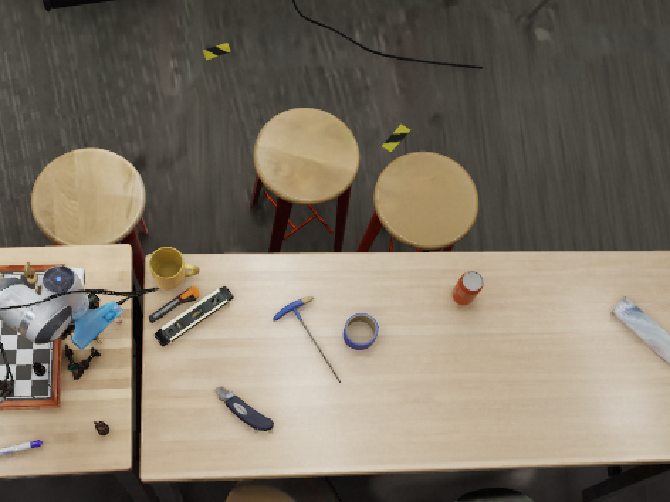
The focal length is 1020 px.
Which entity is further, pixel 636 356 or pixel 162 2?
pixel 162 2

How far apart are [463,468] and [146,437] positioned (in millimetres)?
805

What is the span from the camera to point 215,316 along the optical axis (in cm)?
269.9

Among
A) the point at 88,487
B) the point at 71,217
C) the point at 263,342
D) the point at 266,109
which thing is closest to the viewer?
the point at 263,342

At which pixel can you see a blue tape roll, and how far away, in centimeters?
[371,321], 269.1 centimeters

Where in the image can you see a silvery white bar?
(662, 346)

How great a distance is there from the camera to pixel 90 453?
8.366ft

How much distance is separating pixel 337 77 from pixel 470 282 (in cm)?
168.6

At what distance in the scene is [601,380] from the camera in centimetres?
273.3

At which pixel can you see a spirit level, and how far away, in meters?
(163, 338), 2.652 meters

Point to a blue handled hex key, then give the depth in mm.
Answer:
(284,311), 2701 mm

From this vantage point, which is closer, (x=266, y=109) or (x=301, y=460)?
(x=301, y=460)

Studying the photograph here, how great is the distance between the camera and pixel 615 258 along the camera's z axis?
112.73 inches

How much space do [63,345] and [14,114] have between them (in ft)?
5.219

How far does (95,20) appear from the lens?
4105 millimetres

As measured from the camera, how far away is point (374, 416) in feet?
8.673

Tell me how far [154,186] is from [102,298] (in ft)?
4.101

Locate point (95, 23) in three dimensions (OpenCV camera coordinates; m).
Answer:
(-0.946, -0.902, 4.101)

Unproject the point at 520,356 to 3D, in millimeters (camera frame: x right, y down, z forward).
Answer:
(498, 284, 2736)

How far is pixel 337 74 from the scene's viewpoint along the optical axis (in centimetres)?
412.6

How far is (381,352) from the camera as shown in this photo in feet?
8.876
